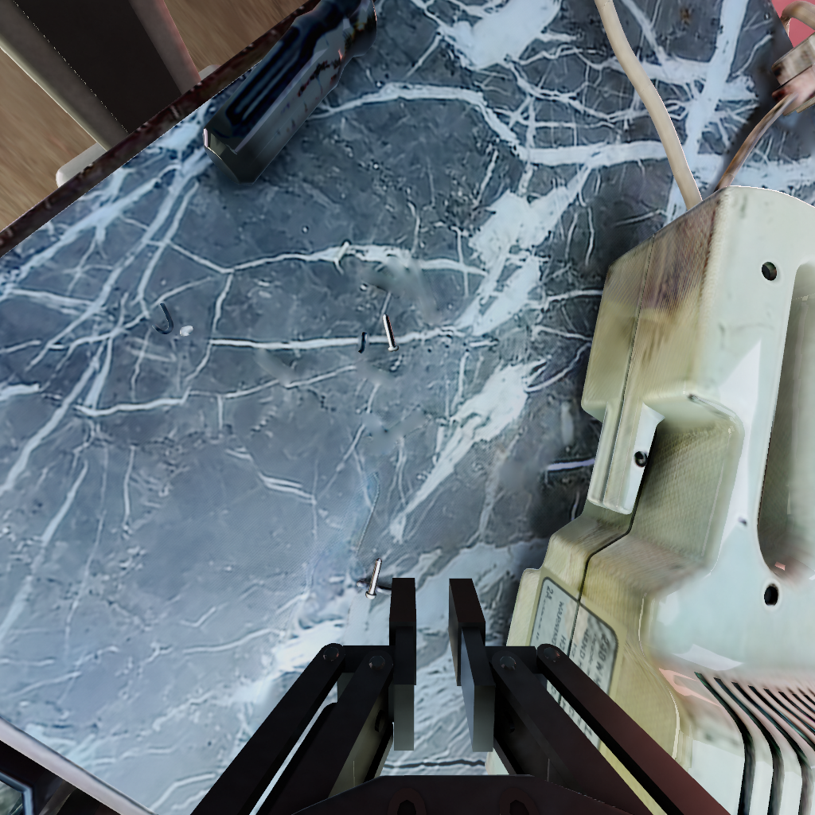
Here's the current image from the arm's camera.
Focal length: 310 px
point x=589, y=512 left or right of hand = right
the black handled screwdriver at pixel x=276, y=113 left or right of hand = left
the cream power cord at pixel x=677, y=169 left or right of hand = right
point x=629, y=558 left or right of hand = right
point x=790, y=84 left or right of hand = right
gripper advance needed to reach the black handled screwdriver at pixel x=276, y=113 = 2.6 cm
